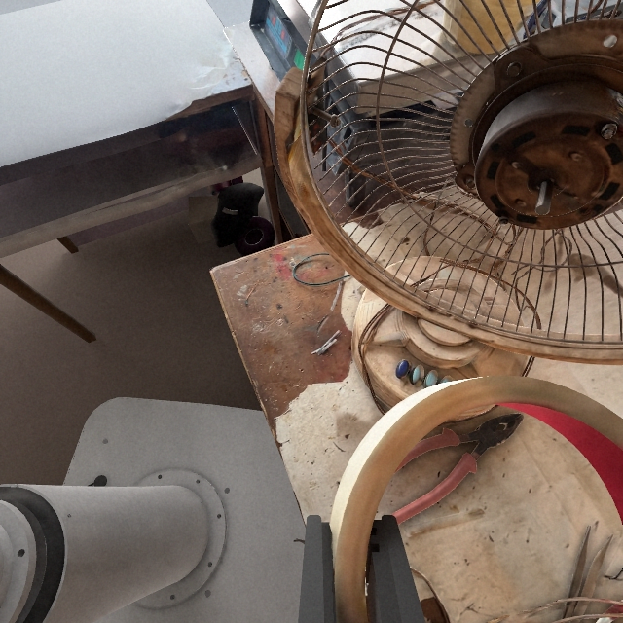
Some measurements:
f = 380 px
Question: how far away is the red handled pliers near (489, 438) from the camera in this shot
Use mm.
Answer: About 442 millimetres.

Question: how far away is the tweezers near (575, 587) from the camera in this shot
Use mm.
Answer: About 388 millimetres.

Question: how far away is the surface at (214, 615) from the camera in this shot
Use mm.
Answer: About 744 millimetres.

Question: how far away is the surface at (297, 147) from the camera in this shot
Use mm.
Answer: About 331 millimetres.

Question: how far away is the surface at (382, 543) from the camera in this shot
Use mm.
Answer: About 89 millimetres.

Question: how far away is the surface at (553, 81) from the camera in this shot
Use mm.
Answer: About 235 millimetres.

